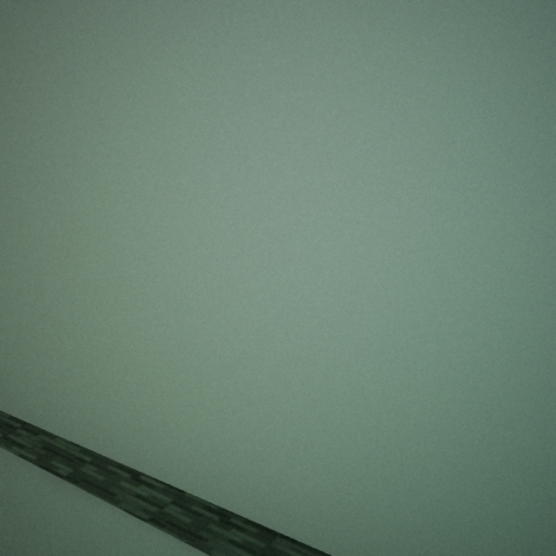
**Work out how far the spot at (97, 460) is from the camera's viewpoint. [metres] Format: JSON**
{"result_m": 3.24}

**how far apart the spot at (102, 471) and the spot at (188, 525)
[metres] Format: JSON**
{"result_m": 0.49}

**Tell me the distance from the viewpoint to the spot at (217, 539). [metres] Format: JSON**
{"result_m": 2.81}

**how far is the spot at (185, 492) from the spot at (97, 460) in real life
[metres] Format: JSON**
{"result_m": 0.42}

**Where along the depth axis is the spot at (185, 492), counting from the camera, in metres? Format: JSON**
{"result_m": 3.05}

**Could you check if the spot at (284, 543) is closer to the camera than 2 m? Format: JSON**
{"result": false}

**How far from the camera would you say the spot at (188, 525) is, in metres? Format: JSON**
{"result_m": 2.88}

